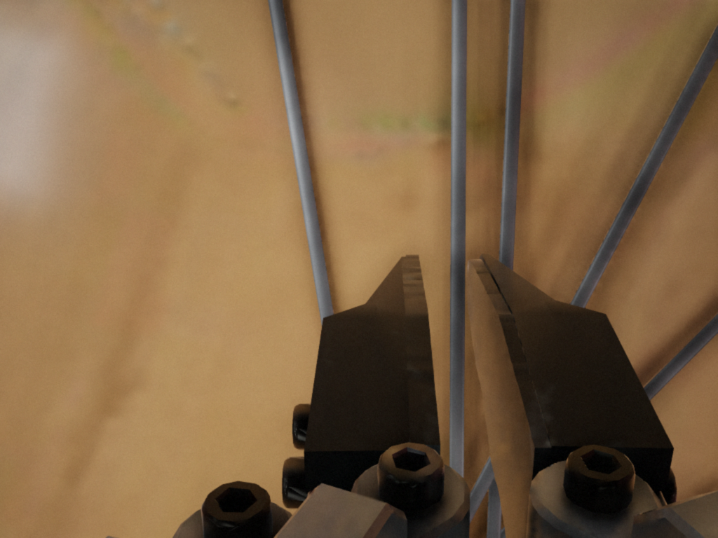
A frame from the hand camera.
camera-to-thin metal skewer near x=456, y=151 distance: 13.7 cm
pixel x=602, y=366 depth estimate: 8.7 cm
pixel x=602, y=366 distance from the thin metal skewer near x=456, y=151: 5.9 cm
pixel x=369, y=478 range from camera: 6.9 cm
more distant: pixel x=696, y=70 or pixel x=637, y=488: Pixel x=696, y=70
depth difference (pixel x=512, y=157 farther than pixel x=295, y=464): 5.6 cm
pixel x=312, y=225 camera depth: 14.7 cm
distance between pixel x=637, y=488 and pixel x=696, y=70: 8.9 cm
